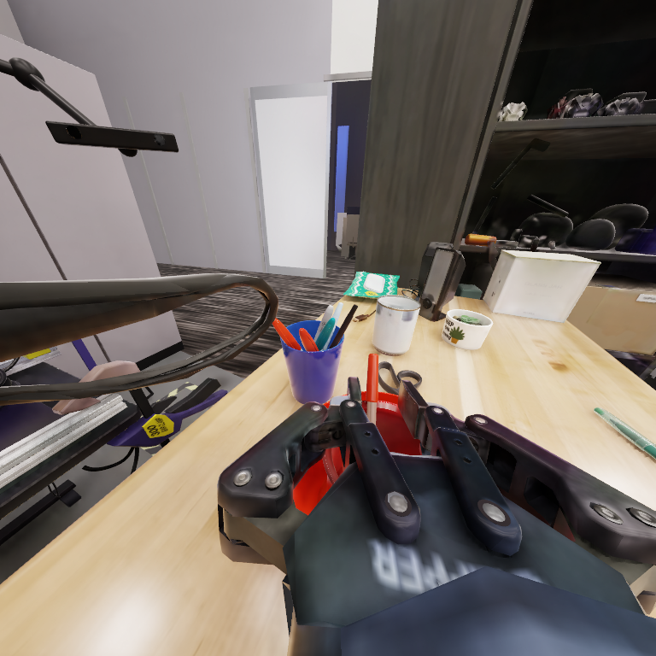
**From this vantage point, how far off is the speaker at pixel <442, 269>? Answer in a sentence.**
The estimated depth of the speaker at pixel <442, 269> from the camera is 49.6cm.

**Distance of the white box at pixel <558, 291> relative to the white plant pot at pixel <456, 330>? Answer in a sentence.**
The white plant pot at pixel <456, 330> and the white box at pixel <558, 291> are 34.7cm apart.

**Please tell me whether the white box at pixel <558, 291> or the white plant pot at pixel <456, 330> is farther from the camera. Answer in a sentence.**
Comparing the white plant pot at pixel <456, 330> and the white box at pixel <558, 291>, the more distant object is the white box.

